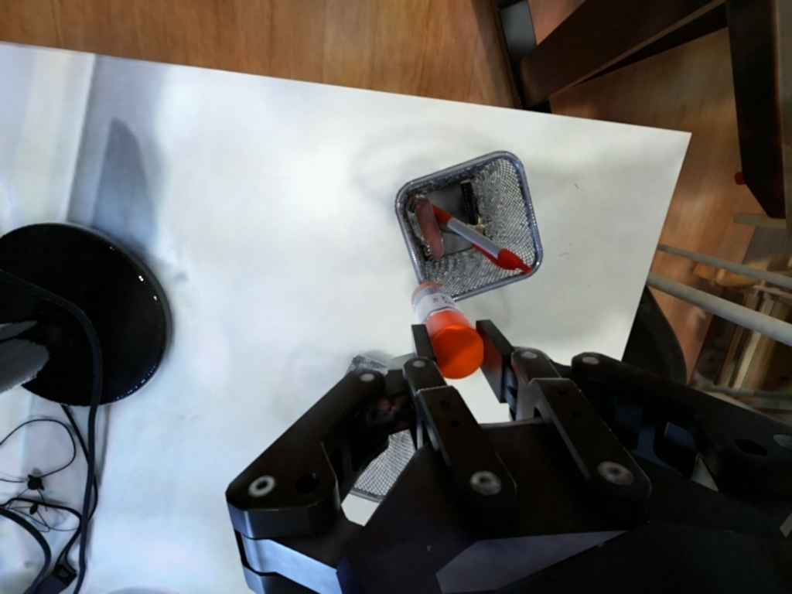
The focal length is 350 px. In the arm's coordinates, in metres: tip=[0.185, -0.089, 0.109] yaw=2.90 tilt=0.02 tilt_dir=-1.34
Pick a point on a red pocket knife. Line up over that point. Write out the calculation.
Red pocket knife: pixel (431, 245)
Where the gripper would land: (430, 299)
Offset right in the picture ≈ 0.016 m
Offset up in the picture ≈ 0.020 m
Picture right, in the arm's axes = (cos(yaw), sin(yaw)) = (cos(2.90), sin(2.90)) = (-0.971, 0.239)
Picture up, in the arm's axes = (-sin(yaw), cos(yaw)) = (-0.239, -0.971)
Move = offset right × picture right + offset up × picture up = 0.016 × (-0.971, 0.239) + 0.020 × (-0.239, -0.971) = (-0.020, -0.016) m
New position = tip + move = (0.185, -0.089) + (-0.020, -0.016) = (0.165, -0.105) m
Distance to move = √((-0.020)² + (-0.016)²) = 0.026 m
Lined up to begin with (within 0.02 m)? 0.026 ≥ 0.02, so no
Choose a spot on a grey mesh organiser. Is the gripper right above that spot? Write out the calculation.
Grey mesh organiser: pixel (448, 193)
Where the gripper would land: (430, 299)
Offset right in the picture ≈ 0.040 m
Offset up in the picture ≈ 0.068 m
Picture right, in the arm's axes = (cos(yaw), sin(yaw)) = (cos(2.90), sin(2.90)) = (-0.971, 0.239)
Picture up, in the arm's axes = (-sin(yaw), cos(yaw)) = (-0.239, -0.971)
Move = offset right × picture right + offset up × picture up = 0.040 × (-0.971, 0.239) + 0.068 × (-0.239, -0.971) = (-0.055, -0.056) m
New position = tip + move = (0.185, -0.089) + (-0.055, -0.056) = (0.130, -0.145) m
Distance to move = √((-0.055)² + (-0.056)²) = 0.078 m
Lined up (within 0.02 m)? 0.078 ≥ 0.02, so no
